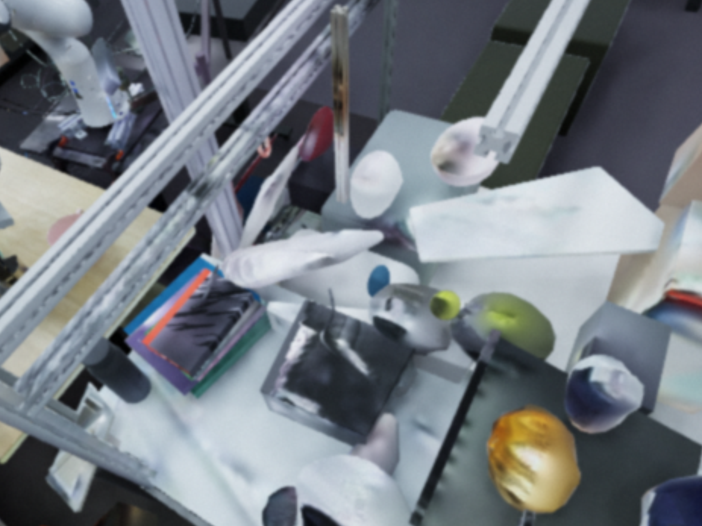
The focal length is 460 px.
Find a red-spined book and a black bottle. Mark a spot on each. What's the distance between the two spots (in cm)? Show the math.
Red-spined book: at (206, 323), depth ≈ 100.6 cm
Black bottle: at (132, 385), depth ≈ 104.3 cm
Difference across the image ≈ 22.6 cm
Depth difference = 104.3 - 100.6 = 3.7 cm
Total distance = √(difference across the image² + depth difference²) = √(22.6² + 3.7²) = 22.9 cm
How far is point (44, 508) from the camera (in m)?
1.712
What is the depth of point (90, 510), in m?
1.690
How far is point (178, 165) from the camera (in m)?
0.681
